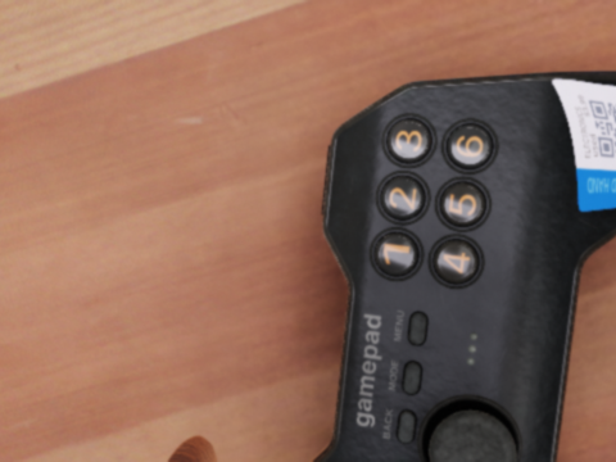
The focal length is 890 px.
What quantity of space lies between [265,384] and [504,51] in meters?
0.12

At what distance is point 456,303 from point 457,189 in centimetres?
2.7

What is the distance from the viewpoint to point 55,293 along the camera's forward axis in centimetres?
25.9

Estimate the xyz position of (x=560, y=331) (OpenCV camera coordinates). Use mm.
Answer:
(59, 24, 213)

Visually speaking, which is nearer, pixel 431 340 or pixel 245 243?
pixel 431 340

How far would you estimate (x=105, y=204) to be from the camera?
256 millimetres

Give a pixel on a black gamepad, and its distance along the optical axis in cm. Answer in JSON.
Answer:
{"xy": [501, 208], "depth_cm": 20.9}

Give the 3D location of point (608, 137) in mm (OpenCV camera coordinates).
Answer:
(70, -22, 211)

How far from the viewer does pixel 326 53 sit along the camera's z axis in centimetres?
25.2

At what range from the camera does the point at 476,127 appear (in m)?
0.21

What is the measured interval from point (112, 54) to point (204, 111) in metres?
0.03

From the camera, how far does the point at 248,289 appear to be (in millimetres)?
257

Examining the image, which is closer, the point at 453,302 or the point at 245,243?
the point at 453,302

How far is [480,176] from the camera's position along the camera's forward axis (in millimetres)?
209

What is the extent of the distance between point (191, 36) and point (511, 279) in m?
0.11

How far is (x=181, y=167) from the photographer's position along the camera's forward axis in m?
0.26

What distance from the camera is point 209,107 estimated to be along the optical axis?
254 millimetres
